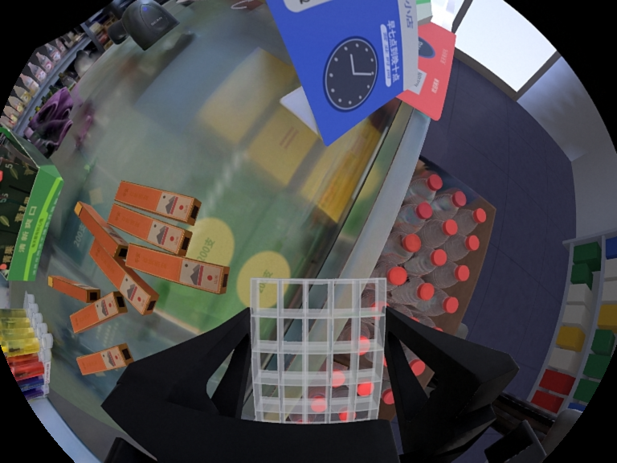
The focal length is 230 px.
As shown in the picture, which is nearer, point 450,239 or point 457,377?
point 457,377

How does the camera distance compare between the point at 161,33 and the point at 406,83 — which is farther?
the point at 161,33

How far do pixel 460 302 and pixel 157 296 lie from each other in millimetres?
469

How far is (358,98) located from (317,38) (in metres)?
0.06

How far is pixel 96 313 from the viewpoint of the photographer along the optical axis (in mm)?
116

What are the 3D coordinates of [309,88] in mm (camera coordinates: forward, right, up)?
(110, 1, 81)

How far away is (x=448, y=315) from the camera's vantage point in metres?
0.37

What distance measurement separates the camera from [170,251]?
0.416 ft

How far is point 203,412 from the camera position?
0.112 ft

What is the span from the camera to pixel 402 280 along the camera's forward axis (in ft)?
1.13

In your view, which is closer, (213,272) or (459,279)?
(213,272)

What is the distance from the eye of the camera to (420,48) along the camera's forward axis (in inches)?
7.18

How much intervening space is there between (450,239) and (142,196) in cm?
51.2

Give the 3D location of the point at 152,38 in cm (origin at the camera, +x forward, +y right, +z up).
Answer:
(17.3, -21.2, 26.1)

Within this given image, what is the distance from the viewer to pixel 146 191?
13.4 cm

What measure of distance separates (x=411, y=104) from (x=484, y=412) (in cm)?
21.3

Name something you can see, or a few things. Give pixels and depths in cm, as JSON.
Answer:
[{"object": "clear white tray", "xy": [271, 378], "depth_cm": 10.7}, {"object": "green display box", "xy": [56, 182], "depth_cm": 13.7}, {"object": "orange rectangular box", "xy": [104, 313], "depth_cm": 11.6}]

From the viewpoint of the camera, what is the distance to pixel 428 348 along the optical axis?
0.06 meters
